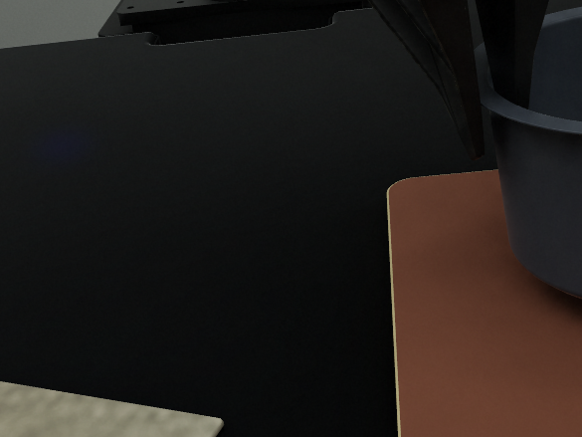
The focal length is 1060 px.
Between the spot at pixel (x=548, y=49) and the spot at pixel (x=168, y=250), the one that lies farther from the camera is the spot at pixel (x=168, y=250).
Between the spot at pixel (x=326, y=105) and the spot at pixel (x=563, y=374), the one that lies farther from the camera is the spot at pixel (x=326, y=105).
Between the spot at pixel (x=155, y=361) and the spot at pixel (x=276, y=203), the one that lies farther from the camera is the spot at pixel (x=276, y=203).
The spot at pixel (x=248, y=91) appears at a camera distance of 0.673m.
